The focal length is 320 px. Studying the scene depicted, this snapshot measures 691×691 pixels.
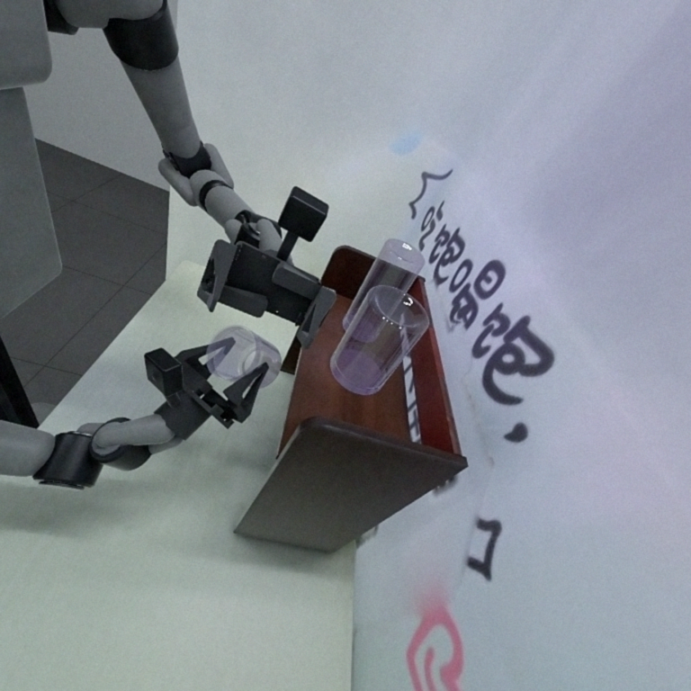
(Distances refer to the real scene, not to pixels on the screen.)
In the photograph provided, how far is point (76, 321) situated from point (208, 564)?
4.973 ft

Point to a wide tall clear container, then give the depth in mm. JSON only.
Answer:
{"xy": [368, 349], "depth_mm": 445}

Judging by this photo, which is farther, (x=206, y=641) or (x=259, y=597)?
(x=259, y=597)

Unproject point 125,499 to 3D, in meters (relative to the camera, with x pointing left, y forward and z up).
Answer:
(0.359, 0.529, -0.252)

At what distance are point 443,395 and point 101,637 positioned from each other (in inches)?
21.45

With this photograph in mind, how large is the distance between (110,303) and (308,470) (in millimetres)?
1759

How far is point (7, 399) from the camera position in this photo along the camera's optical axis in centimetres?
68.0

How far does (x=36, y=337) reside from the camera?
1.395m

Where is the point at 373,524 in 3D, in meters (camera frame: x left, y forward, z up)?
(-0.043, 0.489, -0.271)

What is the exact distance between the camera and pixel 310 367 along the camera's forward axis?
1.649ft

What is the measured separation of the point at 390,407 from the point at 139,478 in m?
0.448

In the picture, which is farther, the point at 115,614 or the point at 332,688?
the point at 332,688

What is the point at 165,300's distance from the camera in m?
0.843

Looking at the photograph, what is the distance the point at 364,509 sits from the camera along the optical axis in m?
0.452

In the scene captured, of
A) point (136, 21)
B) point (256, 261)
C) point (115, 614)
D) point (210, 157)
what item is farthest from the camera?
point (210, 157)

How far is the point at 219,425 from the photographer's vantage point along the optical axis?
26.62 inches

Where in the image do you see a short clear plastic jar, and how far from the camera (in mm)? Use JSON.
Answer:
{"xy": [235, 363], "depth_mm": 449}

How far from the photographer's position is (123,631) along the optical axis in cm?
43.3

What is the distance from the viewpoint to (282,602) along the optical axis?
52.0 centimetres
